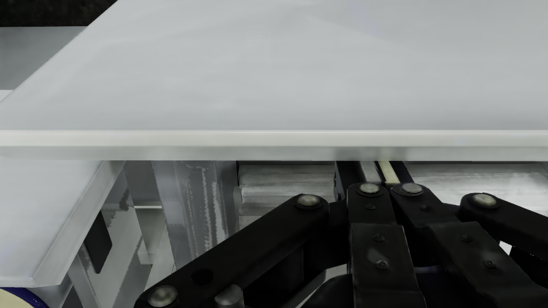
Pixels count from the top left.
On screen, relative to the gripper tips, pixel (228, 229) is lower.
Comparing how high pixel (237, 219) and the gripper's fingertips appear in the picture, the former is lower.
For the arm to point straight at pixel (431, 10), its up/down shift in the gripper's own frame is 5 centimeters up.
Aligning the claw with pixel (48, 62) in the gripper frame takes 12 centimeters to the left and 4 centimeters up.
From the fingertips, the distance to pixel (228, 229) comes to 18 centimeters.
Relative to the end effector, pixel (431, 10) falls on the right.
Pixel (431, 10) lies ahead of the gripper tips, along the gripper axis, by 7 centimeters.
